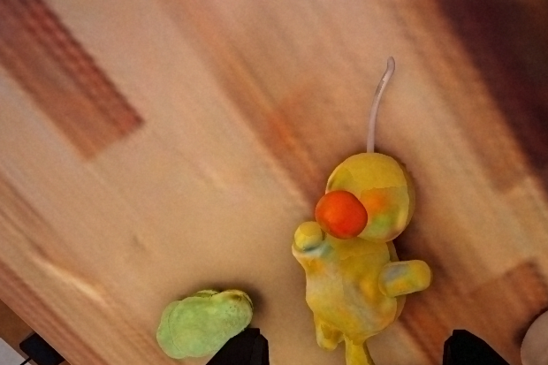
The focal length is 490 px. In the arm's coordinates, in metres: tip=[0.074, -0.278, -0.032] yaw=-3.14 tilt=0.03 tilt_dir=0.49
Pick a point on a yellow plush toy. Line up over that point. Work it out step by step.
Yellow plush toy: pixel (358, 262)
Going straight down, the gripper lands at: (354, 311)
Gap right in the picture: about 0.001 m
Gap up in the picture: about 0.017 m
Picture right, in the arm's axes = (cos(yaw), sin(yaw)) = (cos(-3.14), sin(-3.14)) = (-1.000, -0.002)
Picture up, in the arm's axes = (-sin(yaw), cos(yaw)) = (0.002, -1.000)
Move = gap right * picture right + gap up * picture up = 0.001 * (-1.000, -0.002) + 0.017 * (0.002, -1.000) = (-0.001, -0.017) m
Target = tip + move = (0.074, -0.278) + (-0.001, -0.017) = (0.073, -0.295) m
Distance to move = sqrt((-0.001)^2 + (-0.017)^2) = 0.017 m
Lined up before moving (within 0.02 m)? 0.017 < 0.02, so yes
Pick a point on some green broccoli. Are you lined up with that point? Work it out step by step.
Green broccoli: pixel (230, 312)
Going straight down, the gripper lands at: (354, 311)
Gap right in the picture: about -0.047 m
Gap up in the picture: about -0.010 m
Picture right, in the arm's axes = (cos(yaw), sin(yaw)) = (cos(-3.14), sin(-3.14)) = (-1.000, -0.002)
Picture up, in the arm's axes = (-sin(yaw), cos(yaw)) = (0.002, -1.000)
Move = gap right * picture right + gap up * picture up = -0.047 * (-1.000, -0.002) + (-0.010) * (0.002, -1.000) = (0.047, 0.010) m
Target = tip + move = (0.074, -0.278) + (0.047, 0.010) = (0.121, -0.268) m
Distance to move = sqrt(0.047^2 + 0.010^2) = 0.048 m
Lined up (within 0.02 m)? 0.048 >= 0.02, so no
